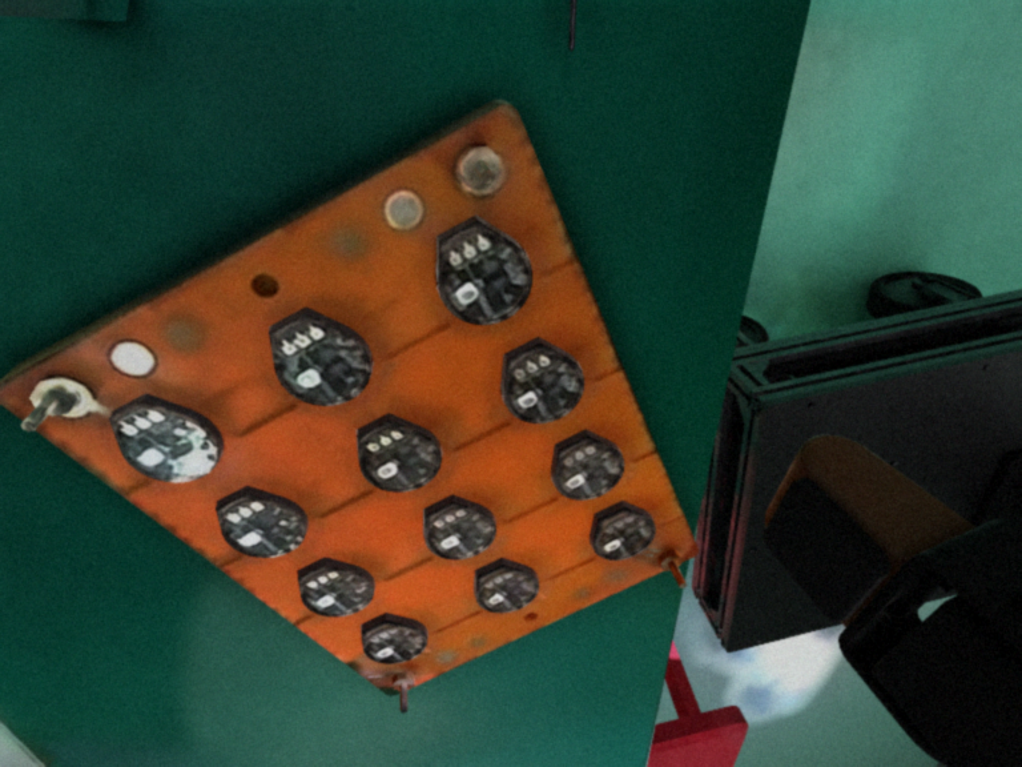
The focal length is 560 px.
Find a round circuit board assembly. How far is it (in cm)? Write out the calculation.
Position in the image: (512, 585)
Endpoints: (473, 585), (538, 585)
Apparent size = 538 − 473 = 65 px
Actual size ≈ 2.6 cm
Depth = focal length × actual size ÷ apparent size = 560 × 2.6 ÷ 65 = 22.4 cm
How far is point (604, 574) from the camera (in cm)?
22.8
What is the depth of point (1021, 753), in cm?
8.1
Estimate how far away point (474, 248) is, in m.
0.143
